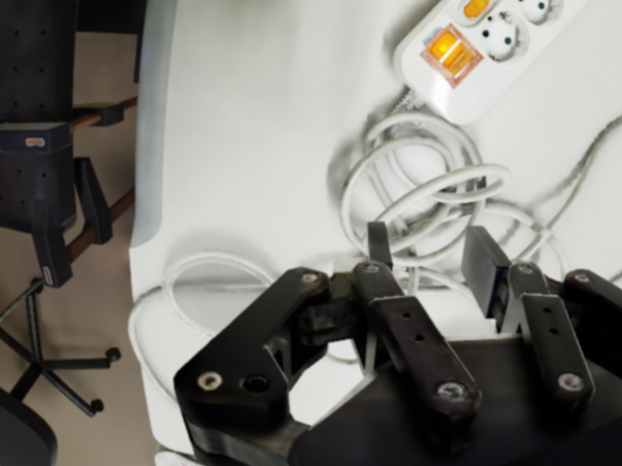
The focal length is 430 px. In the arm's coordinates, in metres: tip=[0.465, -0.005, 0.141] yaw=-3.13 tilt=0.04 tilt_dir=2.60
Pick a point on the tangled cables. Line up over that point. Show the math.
Tangled cables: at (402, 204)
Spot straight below the gripper: (382, 151)
Gap right in the picture ≈ 0.008 m
Gap up in the picture ≈ -0.020 m
Picture right, in the arm's axes = (cos(yaw), sin(yaw)) = (cos(-3.13), sin(-3.13)) = (-1.000, -0.012)
Picture up, in the arm's axes = (-sin(yaw), cos(yaw)) = (0.012, -1.000)
Move = gap right * picture right + gap up * picture up = 0.008 * (-1.000, -0.012) + (-0.020) * (0.012, -1.000) = (-0.008, 0.020) m
New position = tip + move = (0.465, -0.005) + (-0.008, 0.020) = (0.457, 0.015) m
Distance to move = sqrt((-0.008)^2 + 0.020^2) = 0.022 m
Lined up before moving (within 0.02 m)? 0.022 >= 0.02, so no
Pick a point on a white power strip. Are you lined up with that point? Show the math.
White power strip: at (517, 7)
Spot straight below the gripper: (382, 151)
Gap right in the picture ≈ 0.094 m
Gap up in the picture ≈ 0.113 m
Picture right, in the arm's axes = (cos(yaw), sin(yaw)) = (cos(-3.13), sin(-3.13)) = (-1.000, -0.012)
Picture up, in the arm's axes = (-sin(yaw), cos(yaw)) = (0.012, -1.000)
Move = gap right * picture right + gap up * picture up = 0.094 * (-1.000, -0.012) + 0.113 * (0.012, -1.000) = (-0.093, -0.114) m
New position = tip + move = (0.465, -0.005) + (-0.093, -0.114) = (0.372, -0.119) m
Distance to move = sqrt((-0.093)^2 + (-0.114)^2) = 0.147 m
Lined up (within 0.02 m)? 0.147 >= 0.02, so no
